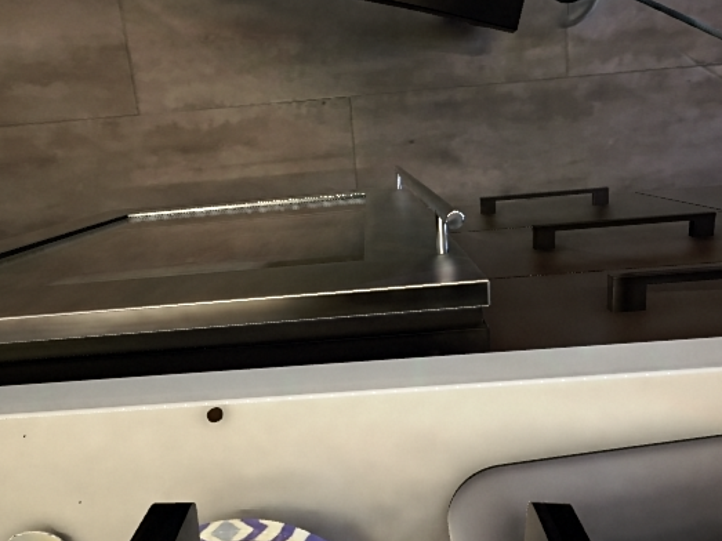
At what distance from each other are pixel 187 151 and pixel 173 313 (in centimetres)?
85.4

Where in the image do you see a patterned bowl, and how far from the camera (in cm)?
[256,526], 26.4 cm

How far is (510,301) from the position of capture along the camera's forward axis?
43.5 cm

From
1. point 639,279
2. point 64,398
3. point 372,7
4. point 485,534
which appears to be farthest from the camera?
point 372,7

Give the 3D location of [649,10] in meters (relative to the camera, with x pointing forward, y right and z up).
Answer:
(1.005, 0.585, 0.529)

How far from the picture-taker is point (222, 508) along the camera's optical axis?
0.303 meters

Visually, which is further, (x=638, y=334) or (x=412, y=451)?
(x=638, y=334)

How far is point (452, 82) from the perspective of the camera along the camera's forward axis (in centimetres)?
104.5

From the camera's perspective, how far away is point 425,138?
3.529 feet

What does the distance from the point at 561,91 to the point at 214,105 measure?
736 mm

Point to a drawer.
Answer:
(645,243)

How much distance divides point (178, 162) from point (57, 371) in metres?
0.836

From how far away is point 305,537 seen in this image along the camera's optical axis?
0.265 m

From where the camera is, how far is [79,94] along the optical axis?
1061mm

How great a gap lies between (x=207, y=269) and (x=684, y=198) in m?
0.831

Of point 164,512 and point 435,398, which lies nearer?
point 164,512

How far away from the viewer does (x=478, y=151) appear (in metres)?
1.081

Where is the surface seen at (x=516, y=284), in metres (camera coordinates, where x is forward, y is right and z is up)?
(0.478, 0.148, -0.013)

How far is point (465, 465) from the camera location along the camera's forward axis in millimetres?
293
